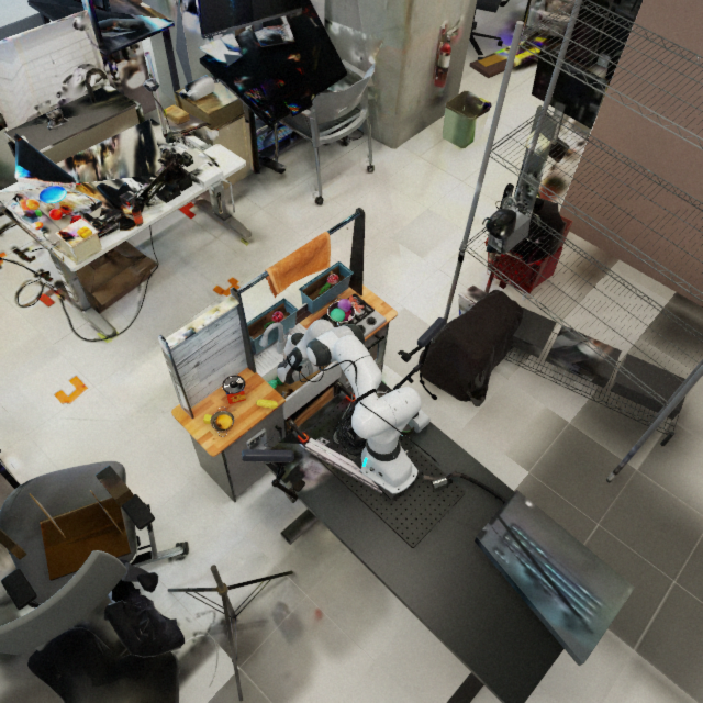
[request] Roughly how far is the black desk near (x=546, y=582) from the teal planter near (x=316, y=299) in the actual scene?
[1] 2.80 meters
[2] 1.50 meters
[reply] [2]
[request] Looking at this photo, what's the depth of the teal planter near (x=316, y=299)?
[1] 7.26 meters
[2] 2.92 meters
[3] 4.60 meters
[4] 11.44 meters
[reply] [2]
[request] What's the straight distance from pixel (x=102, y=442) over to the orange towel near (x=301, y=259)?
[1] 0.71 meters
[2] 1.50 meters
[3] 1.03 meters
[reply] [2]
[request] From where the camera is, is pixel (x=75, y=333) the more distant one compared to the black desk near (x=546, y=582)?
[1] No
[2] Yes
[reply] [2]
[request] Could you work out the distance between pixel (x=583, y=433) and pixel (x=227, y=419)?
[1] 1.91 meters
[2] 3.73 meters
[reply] [1]
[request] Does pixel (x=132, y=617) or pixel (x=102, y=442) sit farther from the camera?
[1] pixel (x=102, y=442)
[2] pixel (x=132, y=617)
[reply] [1]
